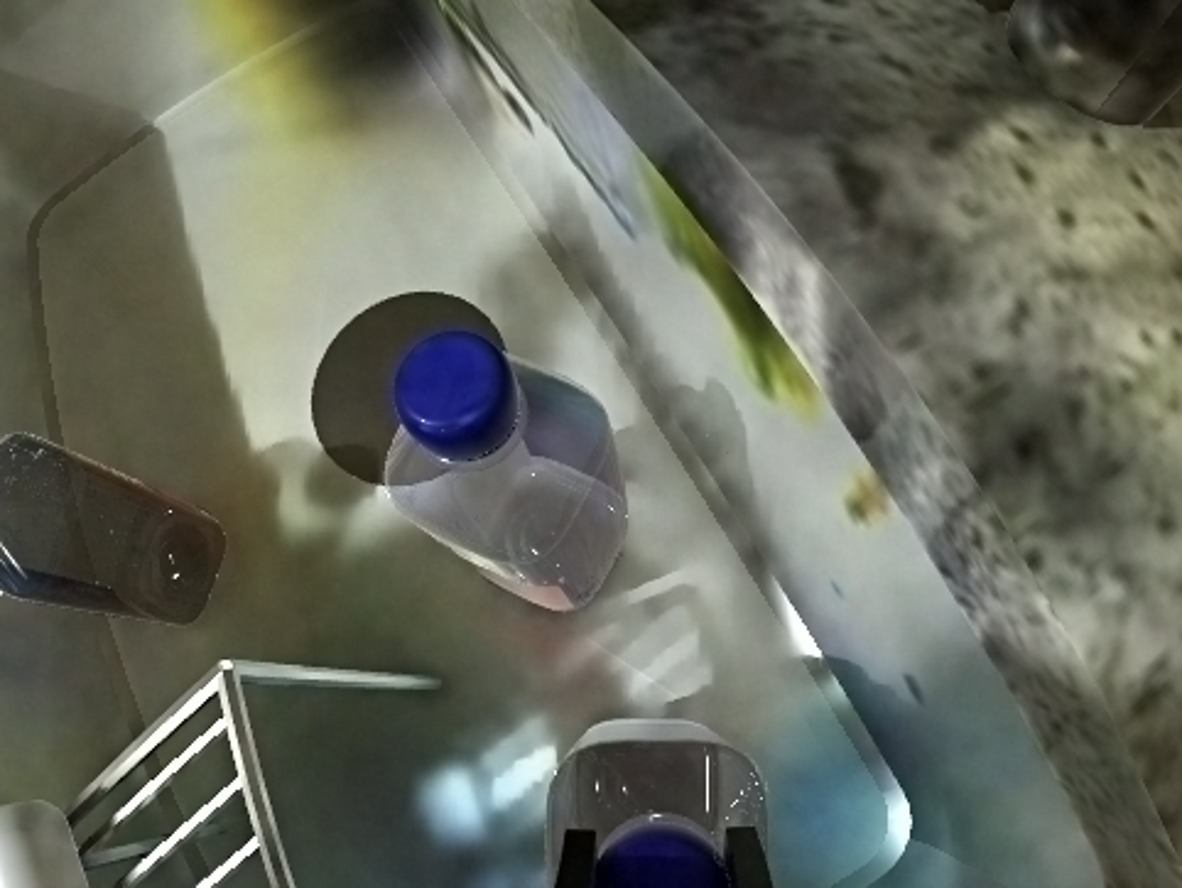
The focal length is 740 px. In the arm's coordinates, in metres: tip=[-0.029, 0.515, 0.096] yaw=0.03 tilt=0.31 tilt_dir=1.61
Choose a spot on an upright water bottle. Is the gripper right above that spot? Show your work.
Upright water bottle: pixel (486, 509)
Going straight down, the gripper lands at: (658, 779)
Offset right in the picture ≈ -0.048 m
Offset up in the picture ≈ 0.089 m
Picture right, in the arm's axes = (cos(yaw), sin(yaw)) = (cos(0.03), sin(0.03)) = (1.000, 0.030)
Picture up, in the arm's axes = (-sin(yaw), cos(yaw)) = (-0.030, 1.000)
Move = offset right × picture right + offset up × picture up = -0.048 × (1.000, 0.030) + 0.089 × (-0.030, 1.000) = (-0.051, 0.088) m
New position = tip + move = (-0.029, 0.515) + (-0.051, 0.088) = (-0.080, 0.603) m
Distance to move = √((-0.051)² + 0.088²) = 0.102 m
Lined up (within 0.02 m)? 0.102 ≥ 0.02, so no
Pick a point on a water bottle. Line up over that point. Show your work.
Water bottle: pixel (35, 545)
Going straight down, the gripper lands at: (658, 779)
Offset right in the picture ≈ -0.232 m
Offset up in the picture ≈ 0.080 m
Picture right, in the arm's axes = (cos(yaw), sin(yaw)) = (cos(0.03), sin(0.03)) = (1.000, 0.030)
Picture up, in the arm's axes = (-sin(yaw), cos(yaw)) = (-0.030, 1.000)
Move = offset right × picture right + offset up × picture up = -0.232 × (1.000, 0.030) + 0.080 × (-0.030, 1.000) = (-0.234, 0.073) m
New position = tip + move = (-0.029, 0.515) + (-0.234, 0.073) = (-0.263, 0.588) m
Distance to move = √((-0.234)² + 0.073²) = 0.245 m
Lined up to begin with (within 0.02 m)? 0.245 ≥ 0.02, so no
